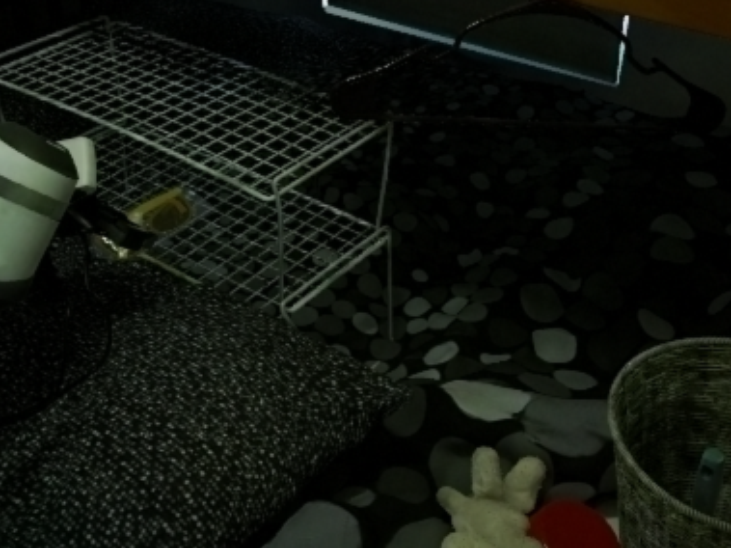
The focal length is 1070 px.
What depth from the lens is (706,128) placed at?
3.595 feet

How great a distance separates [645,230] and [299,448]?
812 millimetres

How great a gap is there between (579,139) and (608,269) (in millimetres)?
440

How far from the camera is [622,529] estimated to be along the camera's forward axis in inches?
45.31

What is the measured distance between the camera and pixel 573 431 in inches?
51.53

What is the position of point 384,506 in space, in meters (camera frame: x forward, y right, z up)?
(1.254, 0.023, -0.265)

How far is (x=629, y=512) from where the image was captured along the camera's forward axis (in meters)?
1.09

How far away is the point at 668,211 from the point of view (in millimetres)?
1775

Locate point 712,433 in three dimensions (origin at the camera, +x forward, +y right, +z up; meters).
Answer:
(1.230, 0.398, -0.181)

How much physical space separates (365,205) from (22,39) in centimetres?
102.0

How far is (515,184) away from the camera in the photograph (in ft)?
6.39

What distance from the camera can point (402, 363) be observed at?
1.53 metres

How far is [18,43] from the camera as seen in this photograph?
235.6 centimetres

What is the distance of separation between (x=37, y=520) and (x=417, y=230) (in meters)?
0.83
